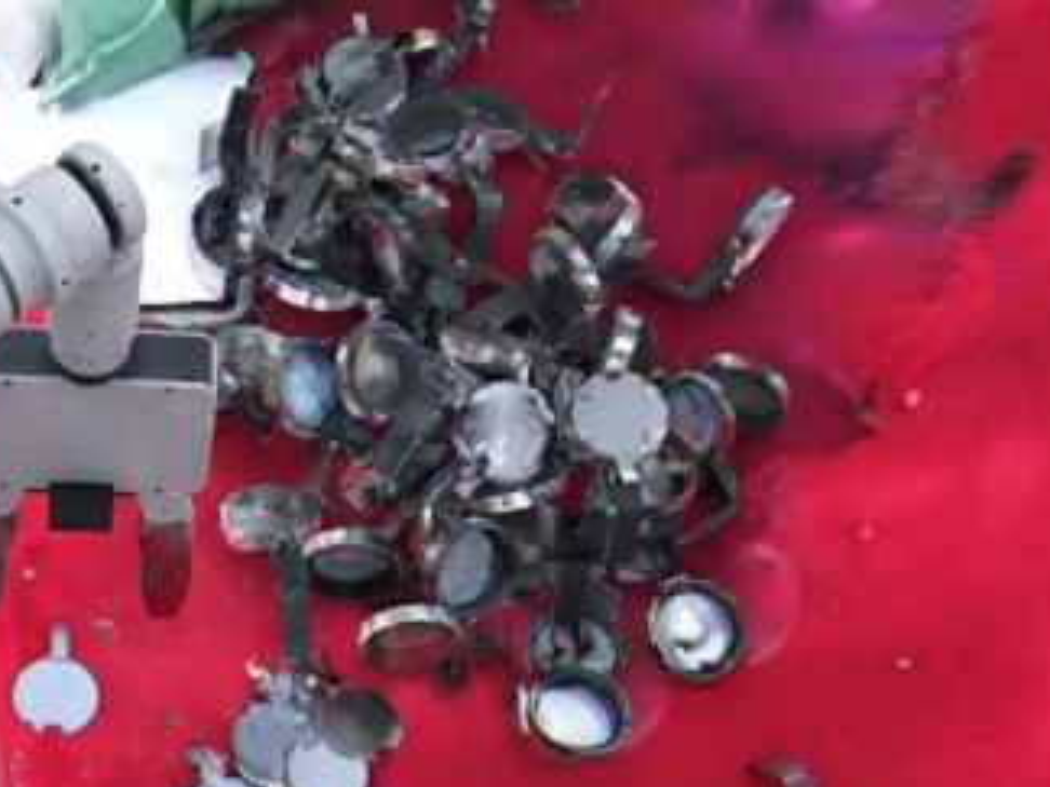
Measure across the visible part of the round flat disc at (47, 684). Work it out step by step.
Real size ≈ 5.5 cm
Opposite edges: (13, 701), (86, 665)
Apparent size = √((86 − 13)² + (701 − 665)²) = 81 px
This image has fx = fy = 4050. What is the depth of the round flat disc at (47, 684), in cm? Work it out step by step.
Distance from the camera = focal length × real size / apparent size = 4050 × 5.5 / 81 = 275.0 cm
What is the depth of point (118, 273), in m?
2.30
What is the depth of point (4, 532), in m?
2.56
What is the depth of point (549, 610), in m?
2.71
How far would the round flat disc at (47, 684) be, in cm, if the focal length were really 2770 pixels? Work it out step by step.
Distance from the camera = focal length × real size / apparent size = 2770 × 5.5 / 81 = 188.1 cm
